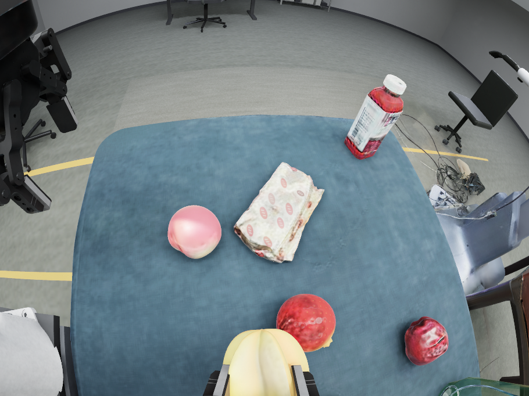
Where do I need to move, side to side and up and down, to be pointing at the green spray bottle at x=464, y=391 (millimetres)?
311 mm right, 161 mm down
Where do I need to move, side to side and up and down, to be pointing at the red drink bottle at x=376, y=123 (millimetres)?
205 mm right, 284 mm up
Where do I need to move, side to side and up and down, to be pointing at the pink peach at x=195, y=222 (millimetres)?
84 mm left, 107 mm up
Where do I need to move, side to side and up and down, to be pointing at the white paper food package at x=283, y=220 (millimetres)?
29 mm right, 109 mm up
